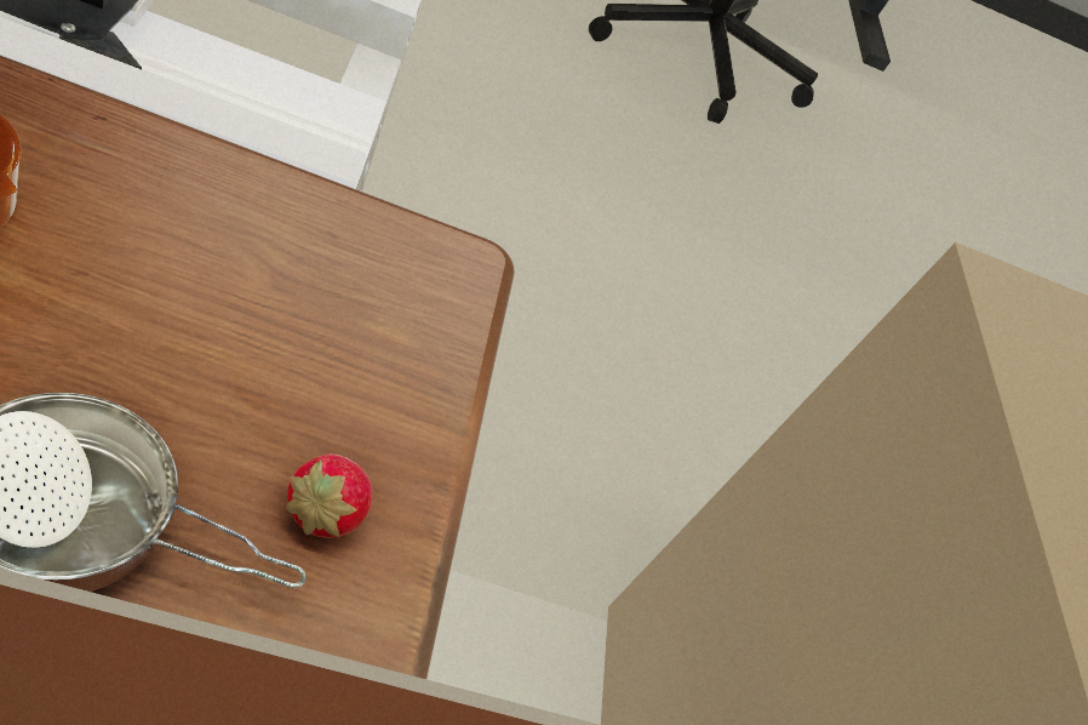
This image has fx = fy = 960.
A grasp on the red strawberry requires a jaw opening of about 4.1 cm.
